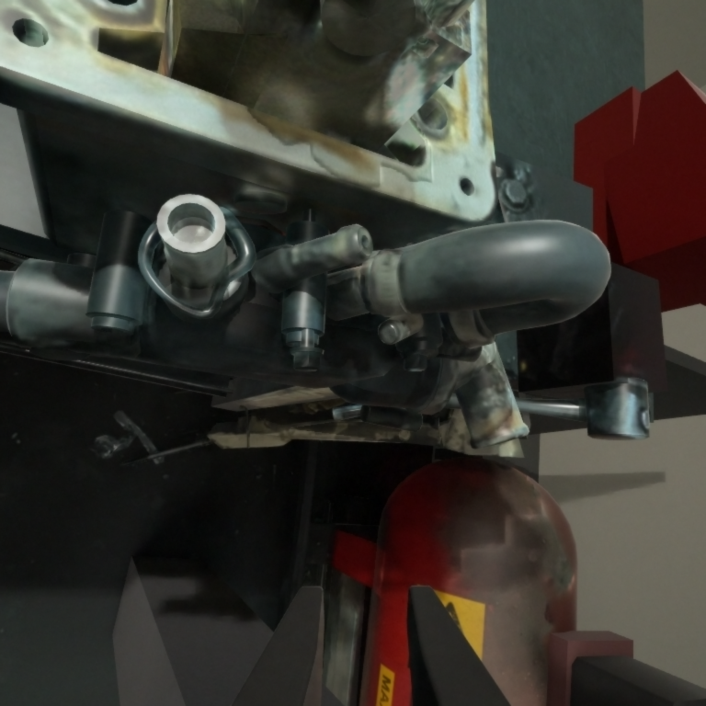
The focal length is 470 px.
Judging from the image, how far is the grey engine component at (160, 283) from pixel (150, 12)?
0.063 m

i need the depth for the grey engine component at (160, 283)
0.127 m

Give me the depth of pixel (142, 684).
0.560 m

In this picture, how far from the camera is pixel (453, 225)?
0.153 m

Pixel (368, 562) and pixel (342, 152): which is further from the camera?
Pixel (368, 562)

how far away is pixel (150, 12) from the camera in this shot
0.110 m

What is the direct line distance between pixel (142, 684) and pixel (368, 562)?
0.413 m

